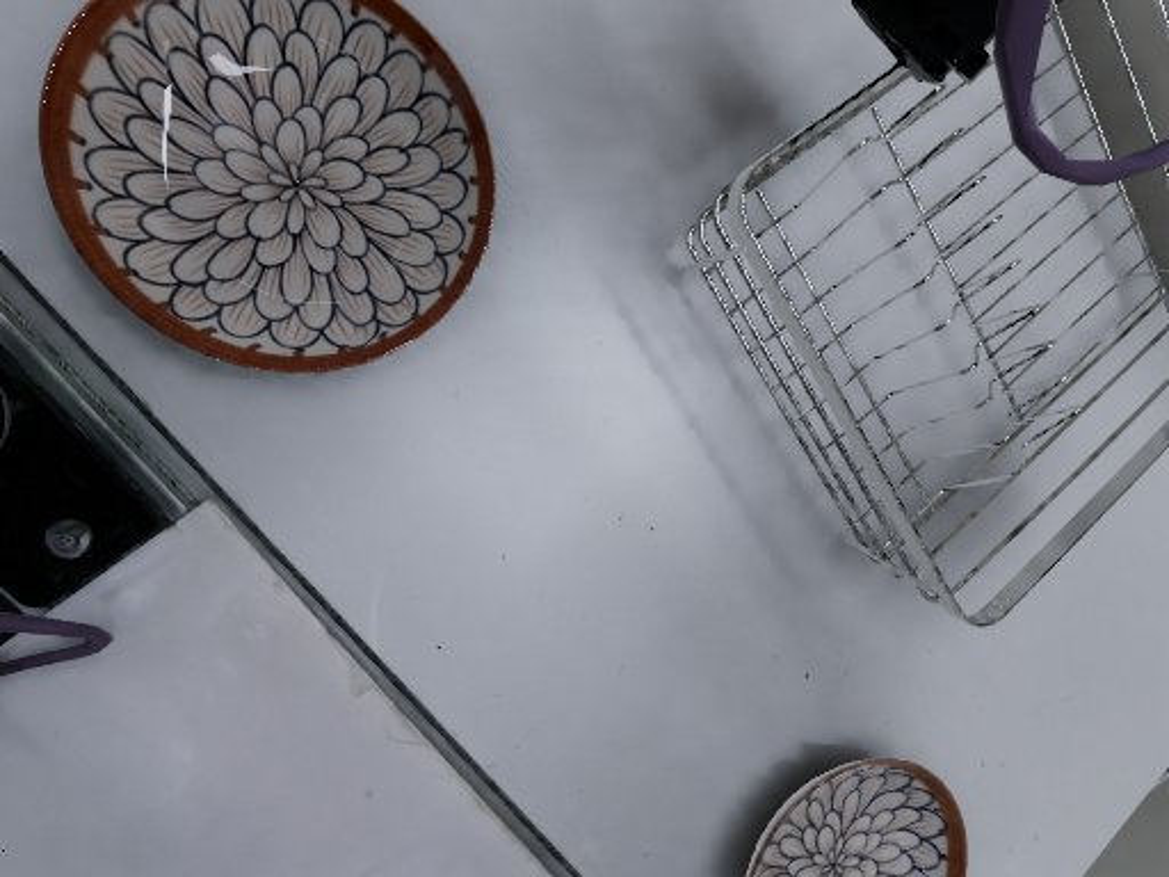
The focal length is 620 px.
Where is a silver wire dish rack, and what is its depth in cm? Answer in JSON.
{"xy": [766, 275], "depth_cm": 31.7}
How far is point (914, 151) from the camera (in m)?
0.476
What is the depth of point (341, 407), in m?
0.362
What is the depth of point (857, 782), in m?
0.486
